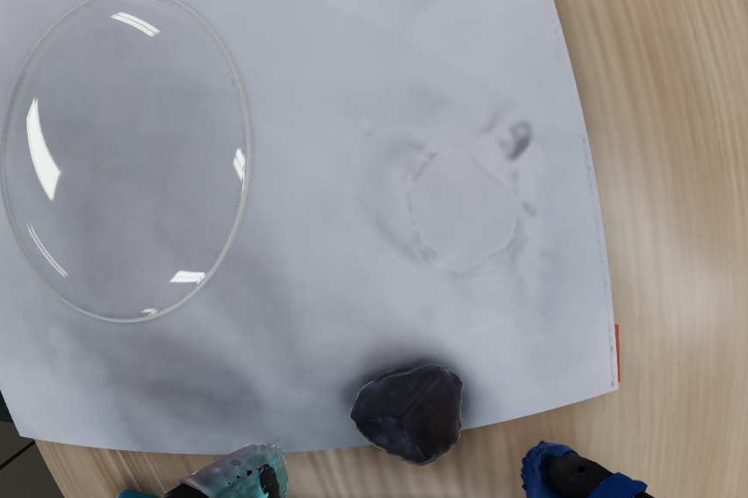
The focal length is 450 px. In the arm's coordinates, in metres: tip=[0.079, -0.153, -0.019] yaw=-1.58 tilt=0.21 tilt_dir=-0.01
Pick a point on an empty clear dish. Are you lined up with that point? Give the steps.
Empty clear dish: pixel (86, 154)
Where the gripper would land: (407, 412)
Offset right in the image ≈ -0.087 m
Offset up in the image ≈ 0.068 m
Image right, in the arm's axes = (cos(yaw), sin(yaw)) = (cos(-1.58), sin(-1.58)) = (-0.009, -1.000)
Image up, in the arm's axes = (-sin(yaw), cos(yaw)) = (1.000, -0.009)
Move = offset right * image right + offset up * image up = -0.087 * (-0.009, -1.000) + 0.068 * (1.000, -0.009) = (0.069, 0.086) m
Goal = tip + move = (0.079, -0.153) + (0.069, 0.086) = (0.148, -0.067) m
Length of the move = sqrt(0.069^2 + 0.086^2) = 0.110 m
Lined up (within 0.02 m)? 0.110 >= 0.02, so no
